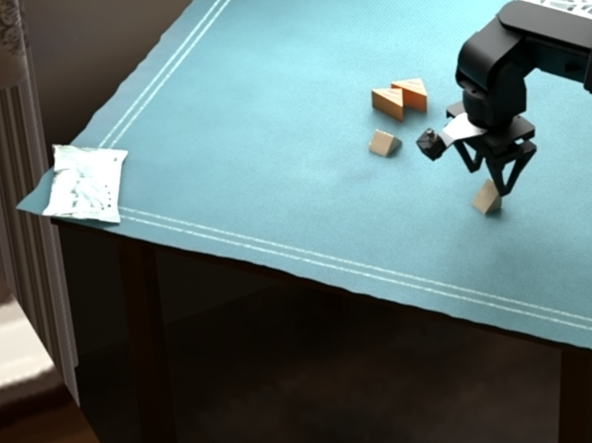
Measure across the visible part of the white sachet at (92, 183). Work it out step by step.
Physical size ≈ 8.4 cm
Edge pixels: (53, 179), (118, 186)
Size in pixels = √((118 − 53)² + (186 − 179)²) = 65 px
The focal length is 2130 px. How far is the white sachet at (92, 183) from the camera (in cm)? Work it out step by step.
Distance from the camera = focal length × physical size / size in pixels = 2130 × 8.4 / 65 = 275.3 cm
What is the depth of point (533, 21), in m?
2.523
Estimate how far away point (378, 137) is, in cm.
279.0
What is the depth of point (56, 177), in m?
2.736
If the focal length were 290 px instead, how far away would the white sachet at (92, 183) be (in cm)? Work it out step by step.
Distance from the camera = focal length × physical size / size in pixels = 290 × 8.4 / 65 = 37.5 cm
